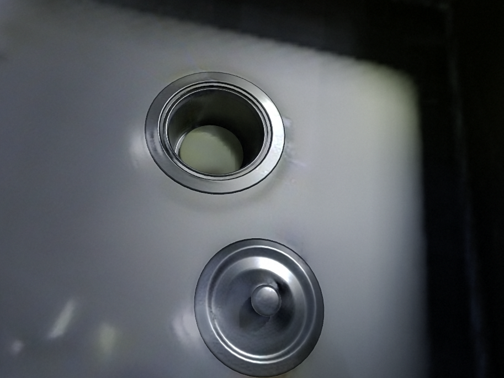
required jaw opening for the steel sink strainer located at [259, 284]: 7.8 cm
